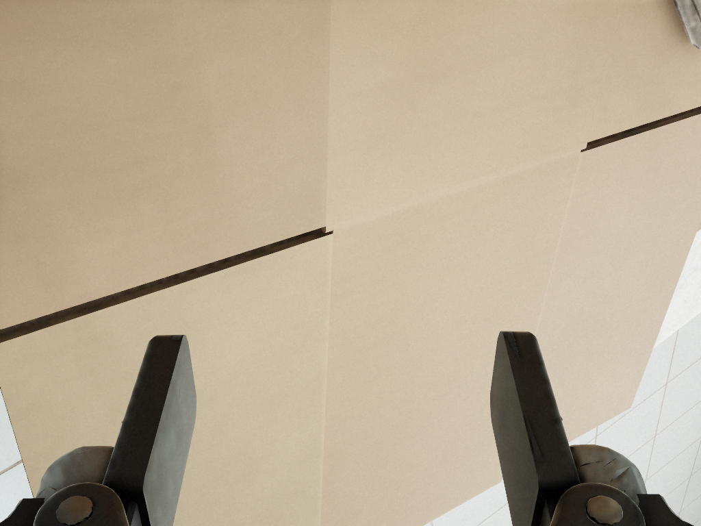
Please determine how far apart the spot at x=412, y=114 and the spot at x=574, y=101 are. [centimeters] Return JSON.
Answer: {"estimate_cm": 8.3}
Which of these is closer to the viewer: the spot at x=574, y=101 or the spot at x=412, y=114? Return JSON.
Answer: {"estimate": "spot at x=412, y=114"}
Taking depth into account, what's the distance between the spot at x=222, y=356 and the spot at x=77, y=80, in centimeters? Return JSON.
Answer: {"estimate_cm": 11.4}
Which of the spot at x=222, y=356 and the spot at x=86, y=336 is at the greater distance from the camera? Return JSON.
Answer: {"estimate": "spot at x=222, y=356"}
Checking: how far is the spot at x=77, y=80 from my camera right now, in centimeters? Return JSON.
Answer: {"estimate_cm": 19.9}
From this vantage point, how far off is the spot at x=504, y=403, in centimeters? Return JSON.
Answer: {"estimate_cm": 14.5}
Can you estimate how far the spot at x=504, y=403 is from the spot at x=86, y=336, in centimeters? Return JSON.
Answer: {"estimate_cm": 14.5}
